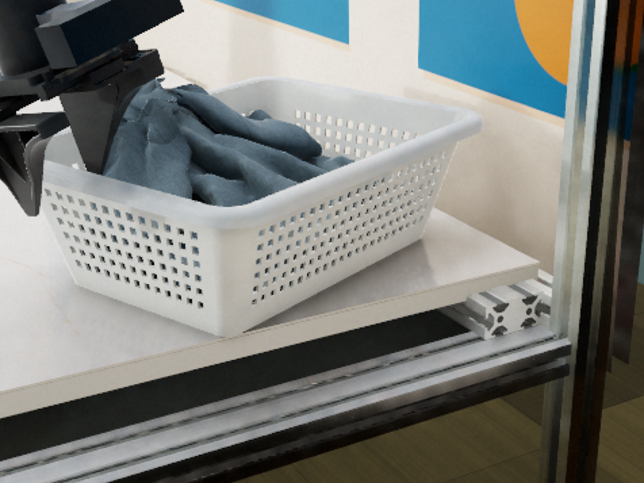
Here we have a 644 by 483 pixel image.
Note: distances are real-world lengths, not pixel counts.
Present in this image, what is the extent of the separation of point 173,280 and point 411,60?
385 mm

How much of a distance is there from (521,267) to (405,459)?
1.20 m

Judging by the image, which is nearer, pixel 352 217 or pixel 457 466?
pixel 352 217

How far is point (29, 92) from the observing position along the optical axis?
68.0 centimetres

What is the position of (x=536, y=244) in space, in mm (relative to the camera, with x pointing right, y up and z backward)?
(186, -2, -920)

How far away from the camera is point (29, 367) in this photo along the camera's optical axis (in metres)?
0.73

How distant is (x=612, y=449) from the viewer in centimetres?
204.9

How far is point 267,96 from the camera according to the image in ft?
3.41

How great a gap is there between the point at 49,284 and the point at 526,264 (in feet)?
1.28

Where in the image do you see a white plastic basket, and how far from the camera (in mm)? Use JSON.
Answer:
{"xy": [221, 278], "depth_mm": 734}

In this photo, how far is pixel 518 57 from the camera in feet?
2.92

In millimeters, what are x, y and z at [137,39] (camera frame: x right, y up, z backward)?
(-295, 322, -1734)

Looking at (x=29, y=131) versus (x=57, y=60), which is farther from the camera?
(x=29, y=131)

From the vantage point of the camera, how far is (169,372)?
2.478ft

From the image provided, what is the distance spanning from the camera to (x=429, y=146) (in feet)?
2.76

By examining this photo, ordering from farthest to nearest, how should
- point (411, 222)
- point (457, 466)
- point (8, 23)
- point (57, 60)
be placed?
point (457, 466), point (411, 222), point (8, 23), point (57, 60)

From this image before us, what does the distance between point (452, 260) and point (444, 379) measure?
0.451 ft

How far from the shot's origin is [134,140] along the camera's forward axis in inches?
34.29
